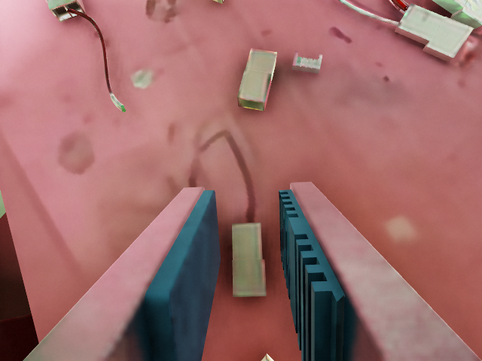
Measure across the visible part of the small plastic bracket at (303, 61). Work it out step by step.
Real size ≈ 1.1 cm
Opposite edges: (293, 60), (320, 64)
Size in the image = √((320 - 293)² + (64 - 60)²) = 27 px
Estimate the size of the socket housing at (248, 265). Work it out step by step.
Real size ≈ 2.4 cm
Opposite edges: (248, 222), (249, 296)
Size in the image = √((249 - 248)² + (296 - 222)²) = 74 px
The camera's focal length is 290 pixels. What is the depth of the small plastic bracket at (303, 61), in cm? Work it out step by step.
Depth = focal length · real size / size in the image = 290 · 1.1 / 27 = 11.8 cm
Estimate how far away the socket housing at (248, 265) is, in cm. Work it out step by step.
Depth = focal length · real size / size in the image = 290 · 2.4 / 74 = 9.4 cm
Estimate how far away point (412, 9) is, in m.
0.117
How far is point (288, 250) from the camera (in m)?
0.061
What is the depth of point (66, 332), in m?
0.028
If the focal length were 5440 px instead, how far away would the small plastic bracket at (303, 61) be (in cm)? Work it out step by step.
Depth = focal length · real size / size in the image = 5440 · 1.1 / 27 = 221.6 cm
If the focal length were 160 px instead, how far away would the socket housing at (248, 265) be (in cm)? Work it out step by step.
Depth = focal length · real size / size in the image = 160 · 2.4 / 74 = 5.2 cm
